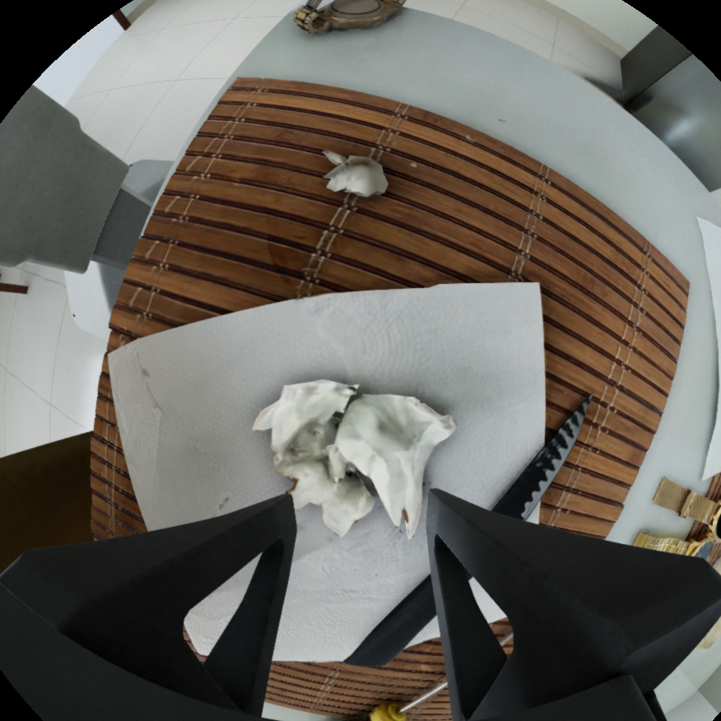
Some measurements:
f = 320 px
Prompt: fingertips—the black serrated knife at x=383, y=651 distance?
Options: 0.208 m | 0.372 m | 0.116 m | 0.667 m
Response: 0.116 m

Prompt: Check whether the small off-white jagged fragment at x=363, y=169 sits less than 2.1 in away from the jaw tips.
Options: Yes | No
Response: No

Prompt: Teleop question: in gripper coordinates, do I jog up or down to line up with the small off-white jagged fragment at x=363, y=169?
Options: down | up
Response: up

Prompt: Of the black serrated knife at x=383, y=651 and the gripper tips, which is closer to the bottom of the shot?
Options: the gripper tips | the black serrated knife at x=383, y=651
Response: the black serrated knife at x=383, y=651

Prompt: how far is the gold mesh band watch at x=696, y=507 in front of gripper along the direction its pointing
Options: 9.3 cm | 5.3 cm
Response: 5.3 cm

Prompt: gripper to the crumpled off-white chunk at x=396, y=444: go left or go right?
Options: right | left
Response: right

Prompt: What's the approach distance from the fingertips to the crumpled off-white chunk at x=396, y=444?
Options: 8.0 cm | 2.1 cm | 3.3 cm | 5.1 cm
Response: 3.3 cm

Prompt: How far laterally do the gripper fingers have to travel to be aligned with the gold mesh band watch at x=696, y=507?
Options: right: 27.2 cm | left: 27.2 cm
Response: right: 27.2 cm

